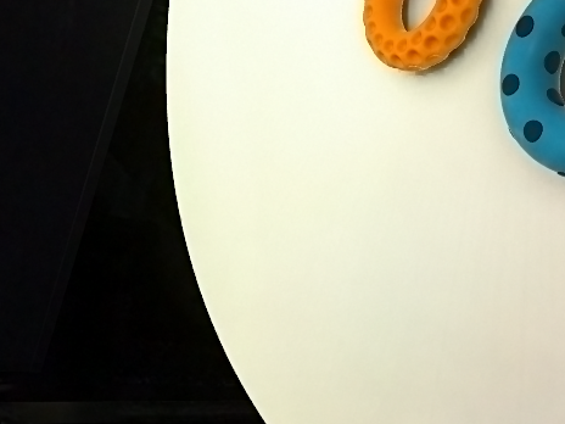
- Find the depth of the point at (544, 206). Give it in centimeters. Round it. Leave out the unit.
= 36
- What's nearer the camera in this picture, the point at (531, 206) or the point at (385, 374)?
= point at (531, 206)
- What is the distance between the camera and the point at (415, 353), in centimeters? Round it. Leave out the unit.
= 42
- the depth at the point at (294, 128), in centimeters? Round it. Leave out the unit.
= 55
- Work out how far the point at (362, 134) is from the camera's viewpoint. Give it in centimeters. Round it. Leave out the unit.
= 48
